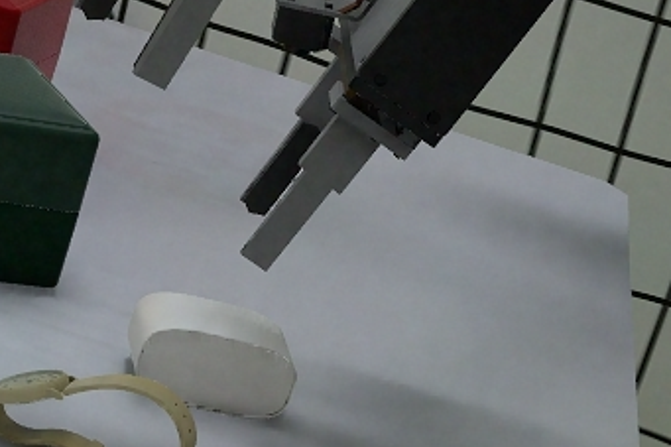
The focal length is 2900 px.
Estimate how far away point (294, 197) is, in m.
1.20
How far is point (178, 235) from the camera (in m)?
1.47
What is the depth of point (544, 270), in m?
1.58
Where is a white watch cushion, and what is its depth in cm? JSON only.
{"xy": [217, 375], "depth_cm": 125.1}
